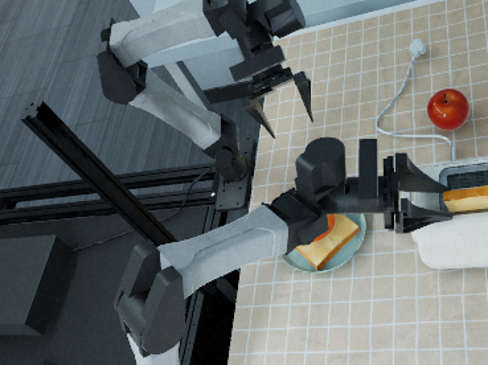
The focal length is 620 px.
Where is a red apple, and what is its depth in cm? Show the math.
Pixel: (448, 107)
Edges: (427, 109), (469, 109)
Apparent span = 469 - 427 = 42 px
Physical span ≈ 7.8 cm
Distance from the camera = focal length * physical span / apparent span = 620 * 7.8 / 42 = 115.1 cm
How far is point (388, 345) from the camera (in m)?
1.06
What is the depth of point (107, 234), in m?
1.53
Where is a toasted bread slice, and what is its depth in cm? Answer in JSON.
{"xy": [455, 201], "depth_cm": 93.5}
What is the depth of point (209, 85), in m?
2.66
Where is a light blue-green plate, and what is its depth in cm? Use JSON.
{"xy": [296, 257], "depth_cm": 122.7}
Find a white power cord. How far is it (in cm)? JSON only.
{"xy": [417, 52], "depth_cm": 135.6}
